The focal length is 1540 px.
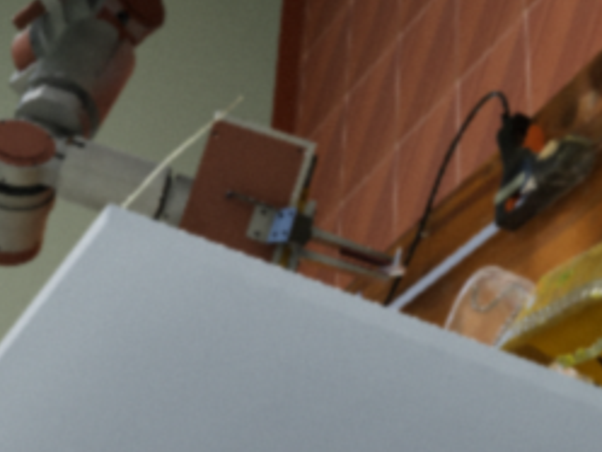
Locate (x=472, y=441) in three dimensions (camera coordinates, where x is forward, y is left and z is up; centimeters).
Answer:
(67.6, -7.6, -9.5)

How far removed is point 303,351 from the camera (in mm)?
625

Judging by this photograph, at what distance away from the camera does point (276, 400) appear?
653 mm

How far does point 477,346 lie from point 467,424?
0.048 m

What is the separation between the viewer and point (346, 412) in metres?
0.659

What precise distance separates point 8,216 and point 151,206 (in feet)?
0.377

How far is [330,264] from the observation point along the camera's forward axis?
121.4 cm

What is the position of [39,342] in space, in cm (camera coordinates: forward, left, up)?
(62.4, 10.5, -4.7)

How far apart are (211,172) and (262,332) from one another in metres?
0.603

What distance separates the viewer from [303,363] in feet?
2.072

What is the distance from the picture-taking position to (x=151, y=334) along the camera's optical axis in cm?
61.8

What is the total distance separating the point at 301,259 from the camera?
4.009ft

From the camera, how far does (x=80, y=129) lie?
4.291ft

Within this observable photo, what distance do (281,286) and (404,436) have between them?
0.118 m

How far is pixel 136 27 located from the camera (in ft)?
4.815

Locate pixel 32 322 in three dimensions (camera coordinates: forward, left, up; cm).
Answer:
(61.4, 10.6, -3.8)
